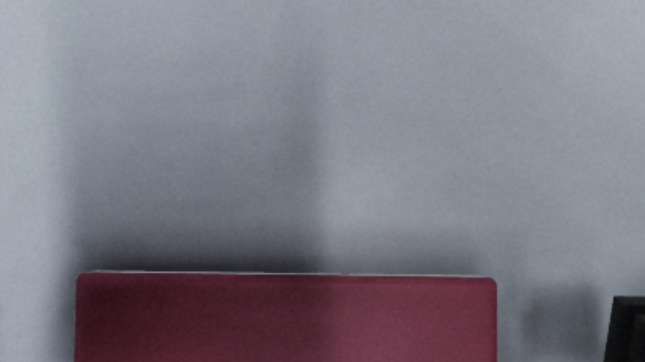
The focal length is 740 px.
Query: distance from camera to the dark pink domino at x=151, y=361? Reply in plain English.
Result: Approximately 7.3 centimetres.
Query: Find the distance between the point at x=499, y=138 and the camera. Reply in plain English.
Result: Roughly 8.5 centimetres from the viewpoint.
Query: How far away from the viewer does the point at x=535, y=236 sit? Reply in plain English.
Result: Approximately 8.4 centimetres.
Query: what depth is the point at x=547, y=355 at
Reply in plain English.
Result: Close to 8.3 centimetres.
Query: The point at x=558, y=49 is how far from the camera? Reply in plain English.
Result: Its depth is about 8.6 centimetres.
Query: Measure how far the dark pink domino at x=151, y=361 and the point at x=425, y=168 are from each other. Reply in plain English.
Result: About 3.6 centimetres apart.
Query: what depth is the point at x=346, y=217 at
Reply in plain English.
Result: I'd say 8.3 centimetres.
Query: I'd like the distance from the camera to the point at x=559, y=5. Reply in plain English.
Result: Around 8.7 centimetres.
